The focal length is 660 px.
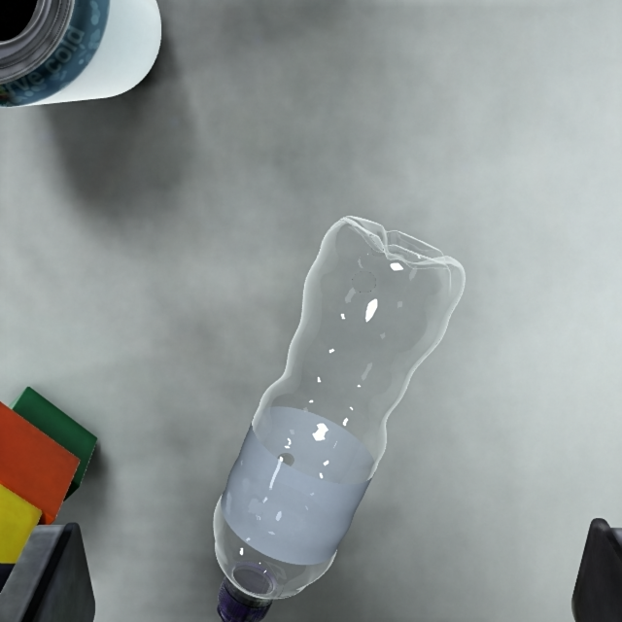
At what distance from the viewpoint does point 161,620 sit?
0.431 meters

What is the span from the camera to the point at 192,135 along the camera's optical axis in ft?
1.099

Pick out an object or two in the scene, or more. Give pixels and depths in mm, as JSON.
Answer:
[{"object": "clear plastic bottle", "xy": [362, 313], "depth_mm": 301}]

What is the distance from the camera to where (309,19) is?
32.4cm

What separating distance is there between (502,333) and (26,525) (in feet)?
0.890

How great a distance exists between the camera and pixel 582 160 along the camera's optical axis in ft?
1.190

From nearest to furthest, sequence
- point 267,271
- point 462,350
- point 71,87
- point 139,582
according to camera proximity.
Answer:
1. point 71,87
2. point 267,271
3. point 462,350
4. point 139,582

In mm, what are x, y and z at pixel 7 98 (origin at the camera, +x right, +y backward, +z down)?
(-82, -178, -57)

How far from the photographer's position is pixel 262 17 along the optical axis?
32.1 cm

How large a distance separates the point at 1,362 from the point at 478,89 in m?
0.296

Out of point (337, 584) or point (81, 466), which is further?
point (337, 584)

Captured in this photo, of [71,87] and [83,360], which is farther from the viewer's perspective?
[83,360]

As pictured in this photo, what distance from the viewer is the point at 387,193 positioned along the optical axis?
35.6 centimetres

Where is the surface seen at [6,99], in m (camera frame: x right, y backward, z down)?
(-0.083, -0.178, -0.057)

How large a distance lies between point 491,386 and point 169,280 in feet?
0.664

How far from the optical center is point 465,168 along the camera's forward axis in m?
0.357

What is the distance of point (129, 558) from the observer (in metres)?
0.412

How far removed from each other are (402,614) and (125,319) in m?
0.278
